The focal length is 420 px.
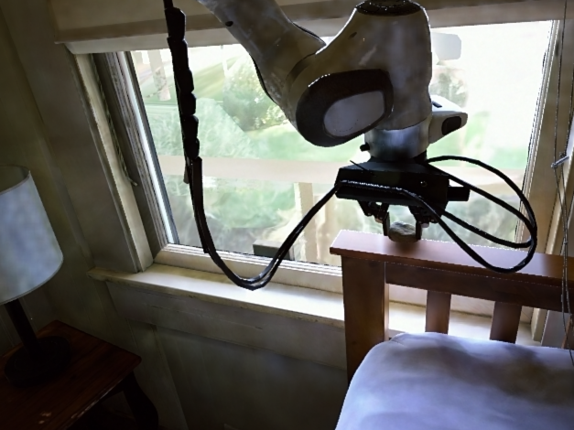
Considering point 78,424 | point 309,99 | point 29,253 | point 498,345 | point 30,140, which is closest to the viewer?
point 309,99

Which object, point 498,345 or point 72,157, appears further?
point 72,157

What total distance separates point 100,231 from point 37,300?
0.438 m

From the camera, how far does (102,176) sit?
0.980 metres

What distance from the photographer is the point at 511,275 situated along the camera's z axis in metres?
0.593

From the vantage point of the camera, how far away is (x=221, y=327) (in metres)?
1.070

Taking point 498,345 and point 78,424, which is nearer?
point 498,345

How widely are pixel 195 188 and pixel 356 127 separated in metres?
0.217

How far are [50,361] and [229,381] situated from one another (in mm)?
456

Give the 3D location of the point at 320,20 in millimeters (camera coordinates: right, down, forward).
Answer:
(51, -291, 637)

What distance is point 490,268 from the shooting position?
0.426 m

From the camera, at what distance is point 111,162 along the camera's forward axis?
97.2 centimetres

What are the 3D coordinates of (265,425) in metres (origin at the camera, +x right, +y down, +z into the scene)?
(-0.063, 0.604, 1.215)

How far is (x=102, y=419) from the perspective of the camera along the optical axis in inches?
60.04

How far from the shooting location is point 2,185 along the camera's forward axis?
100.4cm

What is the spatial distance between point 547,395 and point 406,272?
243 millimetres

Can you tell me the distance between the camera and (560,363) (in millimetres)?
565
